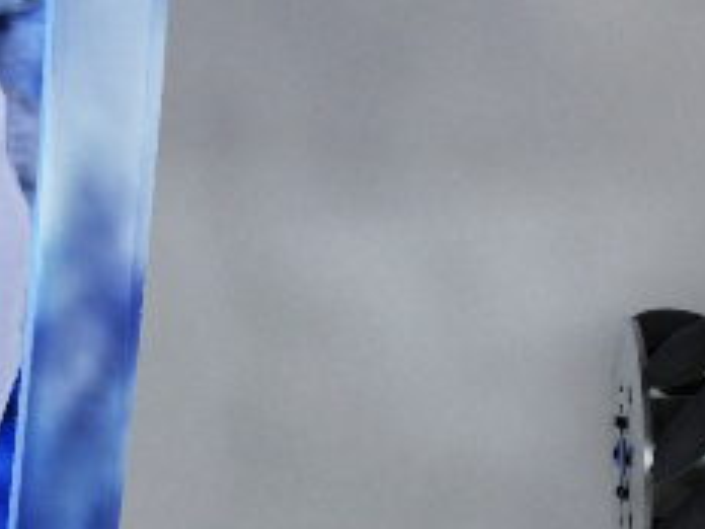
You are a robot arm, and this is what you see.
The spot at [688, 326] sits 100 cm from the camera.
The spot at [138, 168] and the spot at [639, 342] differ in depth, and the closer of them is the spot at [138, 168].
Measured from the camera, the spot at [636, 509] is 97 cm away.
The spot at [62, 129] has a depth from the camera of 31 cm.
